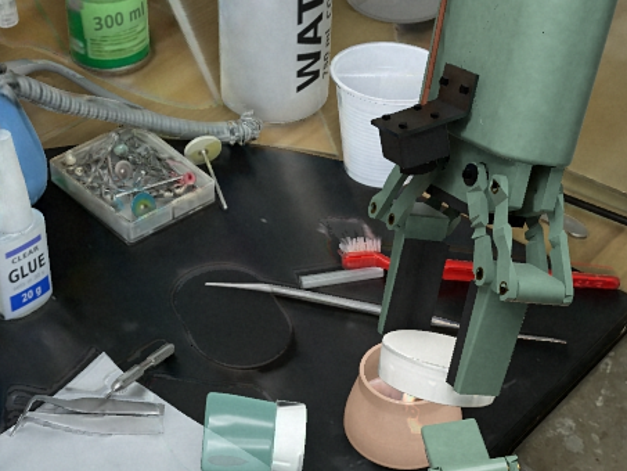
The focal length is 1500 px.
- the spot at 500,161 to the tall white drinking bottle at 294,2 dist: 0.358 metres
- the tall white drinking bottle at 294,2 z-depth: 0.982 metres
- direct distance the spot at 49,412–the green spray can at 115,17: 0.355 metres
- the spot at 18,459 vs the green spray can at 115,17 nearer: the spot at 18,459
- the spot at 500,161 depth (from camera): 0.659 metres
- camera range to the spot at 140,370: 0.834 metres
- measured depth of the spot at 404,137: 0.656 metres
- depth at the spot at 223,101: 1.058 metres
